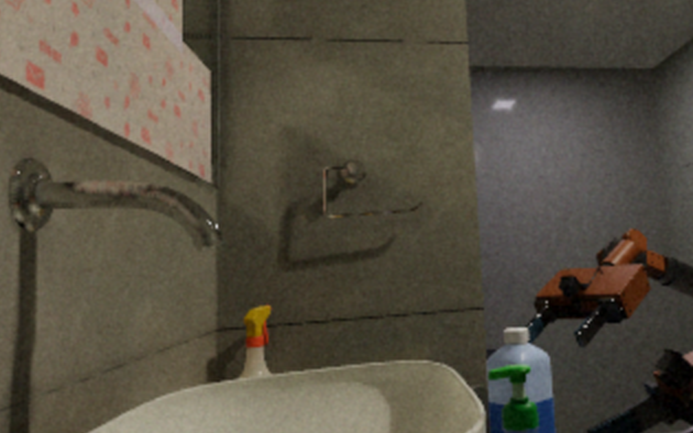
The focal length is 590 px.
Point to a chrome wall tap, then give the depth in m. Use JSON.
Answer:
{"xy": [38, 185], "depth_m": 0.638}

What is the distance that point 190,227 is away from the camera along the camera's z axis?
2.049 ft

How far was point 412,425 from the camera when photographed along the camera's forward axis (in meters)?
0.76

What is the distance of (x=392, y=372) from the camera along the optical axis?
813mm

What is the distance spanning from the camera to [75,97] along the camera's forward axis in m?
0.72

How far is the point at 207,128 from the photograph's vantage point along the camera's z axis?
1228mm

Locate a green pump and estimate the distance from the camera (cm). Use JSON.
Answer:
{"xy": [513, 414], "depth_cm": 45.1}

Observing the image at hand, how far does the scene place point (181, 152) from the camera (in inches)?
41.86
